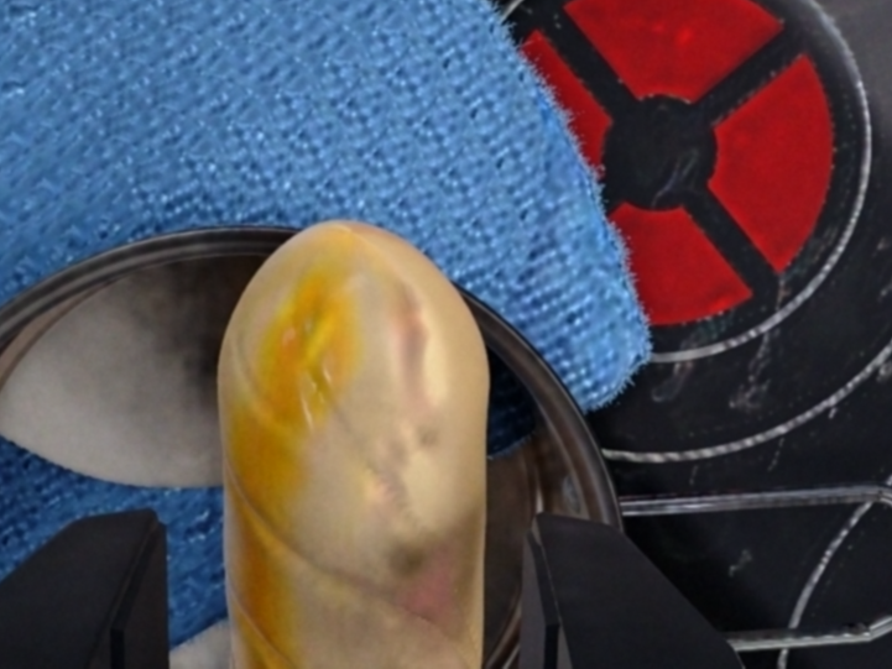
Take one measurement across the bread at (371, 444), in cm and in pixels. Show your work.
Real size ~ 3.0 cm
Endpoints: (223, 444), (485, 444)
Apparent size = 485 - 223 = 262 px
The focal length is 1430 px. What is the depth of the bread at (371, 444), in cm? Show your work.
Depth = focal length * real size / apparent size = 1430 * 3.0 / 262 = 16.4 cm
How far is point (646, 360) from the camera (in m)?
0.210
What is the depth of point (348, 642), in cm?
16.4
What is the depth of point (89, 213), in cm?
20.2
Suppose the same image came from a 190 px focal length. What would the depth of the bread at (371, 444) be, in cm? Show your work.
Depth = focal length * real size / apparent size = 190 * 3.0 / 262 = 2.2 cm
